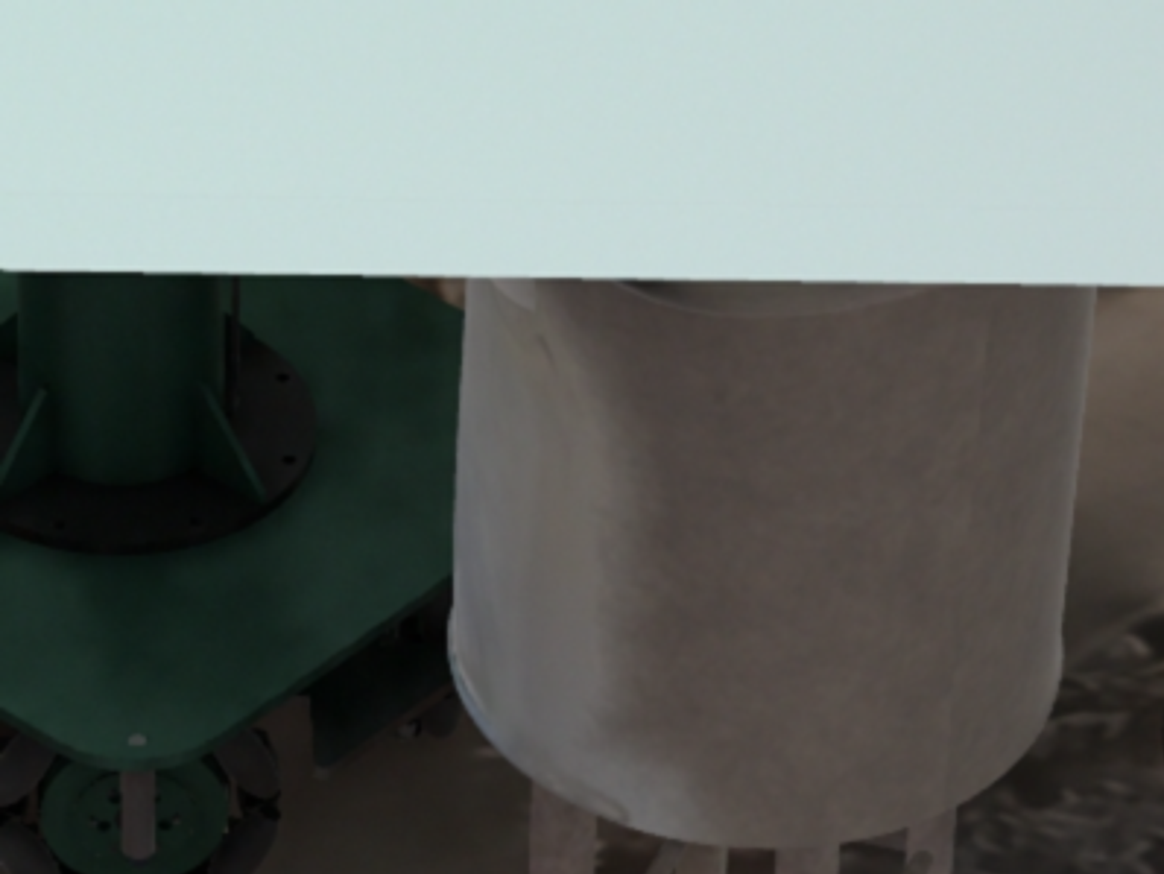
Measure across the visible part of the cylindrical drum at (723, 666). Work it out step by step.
True size ≈ 36.4 cm
Edge pixels: (450, 662), (1061, 671)
Apparent size = √((1061 - 450)² + (671 - 662)²) = 611 px
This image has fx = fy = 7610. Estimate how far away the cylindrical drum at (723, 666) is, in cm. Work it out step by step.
Depth = focal length × true size / apparent size = 7610 × 36.4 / 611 = 453.4 cm
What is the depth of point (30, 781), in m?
4.775
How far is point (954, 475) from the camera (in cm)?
434.6
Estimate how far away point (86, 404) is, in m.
4.792
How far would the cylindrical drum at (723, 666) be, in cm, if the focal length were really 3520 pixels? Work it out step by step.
Depth = focal length × true size / apparent size = 3520 × 36.4 / 611 = 209.7 cm
